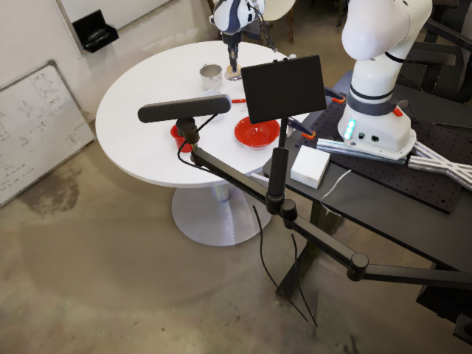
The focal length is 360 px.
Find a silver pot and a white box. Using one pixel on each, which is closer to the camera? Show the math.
Silver pot: at (209, 75), depth ≈ 157.5 cm
White box: at (310, 162), depth ≈ 102.1 cm
Comparison: 102.1 < 157.5
Answer: white box
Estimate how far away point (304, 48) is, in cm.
298.4
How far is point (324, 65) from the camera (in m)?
2.807
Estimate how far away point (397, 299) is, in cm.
162.1
